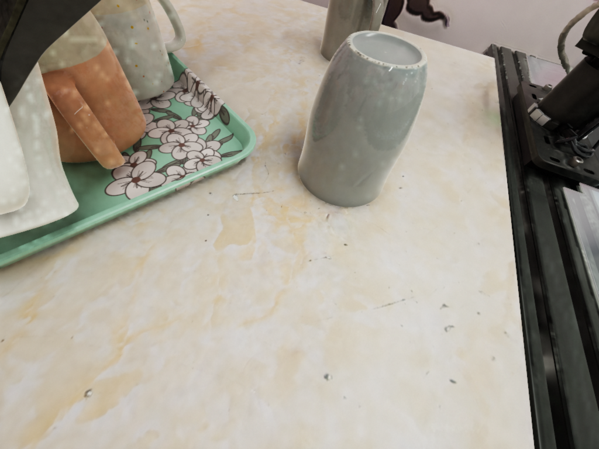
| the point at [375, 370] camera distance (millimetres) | 138 |
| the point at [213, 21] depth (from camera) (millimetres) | 380 |
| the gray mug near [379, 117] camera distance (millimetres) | 137 |
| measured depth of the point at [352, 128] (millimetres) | 145 |
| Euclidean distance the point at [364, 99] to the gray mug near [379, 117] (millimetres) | 14 |
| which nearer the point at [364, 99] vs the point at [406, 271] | point at [364, 99] |
